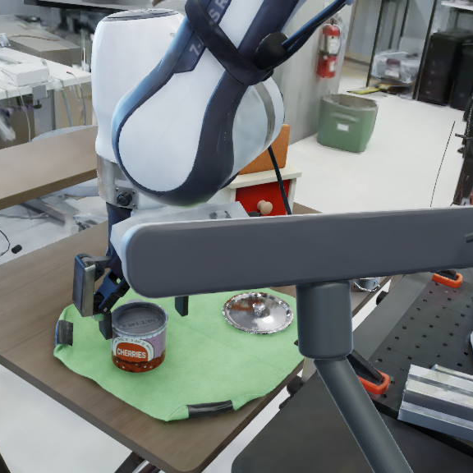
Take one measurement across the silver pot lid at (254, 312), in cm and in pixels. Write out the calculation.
Actual size ~ 9.8 cm
Edges: (222, 312), (292, 312)
Apparent size = 292 - 222 = 70 px
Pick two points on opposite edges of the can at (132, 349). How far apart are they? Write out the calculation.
Actual size ~ 6.2 cm
Edges: (110, 351), (165, 347)
Apparent size = sqrt((165 - 110)**2 + (351 - 347)**2) = 55 px
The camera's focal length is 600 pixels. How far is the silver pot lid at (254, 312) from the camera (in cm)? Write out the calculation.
Distance from the camera = focal length * actual size / apparent size = 600 * 9.8 / 70 = 84.0 cm
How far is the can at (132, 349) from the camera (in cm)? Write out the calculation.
Distance from the camera = focal length * actual size / apparent size = 600 * 6.2 / 55 = 67.6 cm
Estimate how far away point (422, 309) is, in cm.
75.3
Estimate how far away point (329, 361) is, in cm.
26.9
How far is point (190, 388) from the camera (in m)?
0.683
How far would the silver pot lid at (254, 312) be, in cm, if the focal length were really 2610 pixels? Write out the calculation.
Distance from the camera = focal length * actual size / apparent size = 2610 * 9.8 / 70 = 365.4 cm
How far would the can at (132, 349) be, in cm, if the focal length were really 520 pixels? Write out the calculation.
Distance from the camera = focal length * actual size / apparent size = 520 * 6.2 / 55 = 58.6 cm
